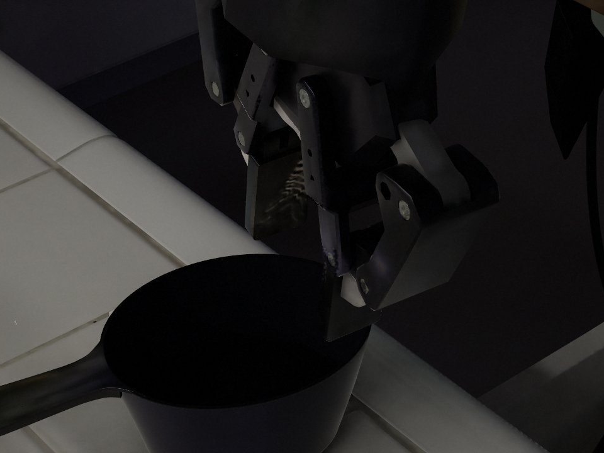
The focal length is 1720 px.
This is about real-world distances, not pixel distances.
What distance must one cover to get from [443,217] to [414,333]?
1.710 meters

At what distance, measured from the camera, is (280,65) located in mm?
514

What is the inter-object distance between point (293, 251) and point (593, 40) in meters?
1.118

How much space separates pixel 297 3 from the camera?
45.3 cm

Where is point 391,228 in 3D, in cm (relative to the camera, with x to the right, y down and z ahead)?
(2.5, 0.1, 48.3)

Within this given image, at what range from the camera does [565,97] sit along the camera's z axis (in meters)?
1.255

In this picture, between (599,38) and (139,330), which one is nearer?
(139,330)

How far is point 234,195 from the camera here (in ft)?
8.018

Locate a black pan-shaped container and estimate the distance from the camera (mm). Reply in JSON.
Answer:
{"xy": [202, 366], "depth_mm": 660}

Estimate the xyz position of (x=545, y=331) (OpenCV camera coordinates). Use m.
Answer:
(0.304, 0.131, 2.162)

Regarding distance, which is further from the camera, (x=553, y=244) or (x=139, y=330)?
(x=553, y=244)

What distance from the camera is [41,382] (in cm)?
60.6

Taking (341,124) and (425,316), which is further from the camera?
(425,316)

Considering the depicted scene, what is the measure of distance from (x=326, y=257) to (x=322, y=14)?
101 mm

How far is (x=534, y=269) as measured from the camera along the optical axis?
2.267 meters

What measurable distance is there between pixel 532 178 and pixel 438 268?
1959 millimetres

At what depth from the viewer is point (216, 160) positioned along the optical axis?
2.521 metres

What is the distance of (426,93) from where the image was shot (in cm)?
47.9
